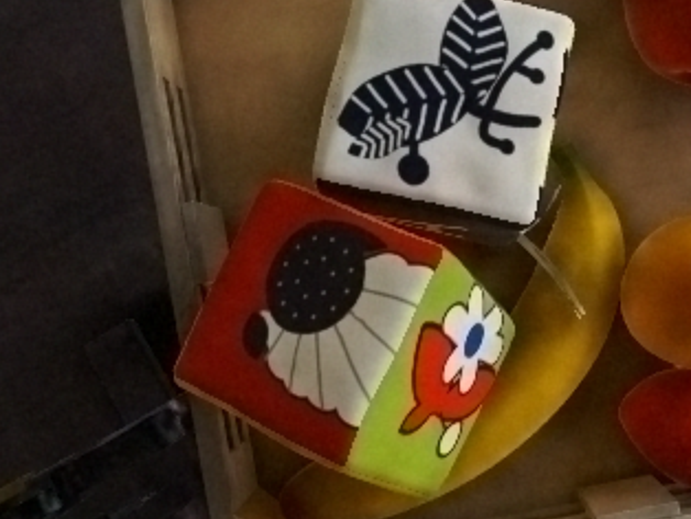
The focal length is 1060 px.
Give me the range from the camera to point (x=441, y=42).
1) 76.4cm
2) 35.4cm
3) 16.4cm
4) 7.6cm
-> 2)
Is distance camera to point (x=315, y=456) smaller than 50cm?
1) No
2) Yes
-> 2)
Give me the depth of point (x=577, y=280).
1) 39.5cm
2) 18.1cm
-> 1)
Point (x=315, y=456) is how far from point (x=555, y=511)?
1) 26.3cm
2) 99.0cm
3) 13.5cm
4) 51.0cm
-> 3)
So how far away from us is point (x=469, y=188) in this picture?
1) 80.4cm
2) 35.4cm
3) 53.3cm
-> 2)
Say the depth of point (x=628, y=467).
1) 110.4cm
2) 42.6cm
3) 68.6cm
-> 2)
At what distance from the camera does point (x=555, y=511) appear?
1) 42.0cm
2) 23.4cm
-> 1)
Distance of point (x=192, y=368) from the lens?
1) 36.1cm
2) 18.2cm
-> 1)
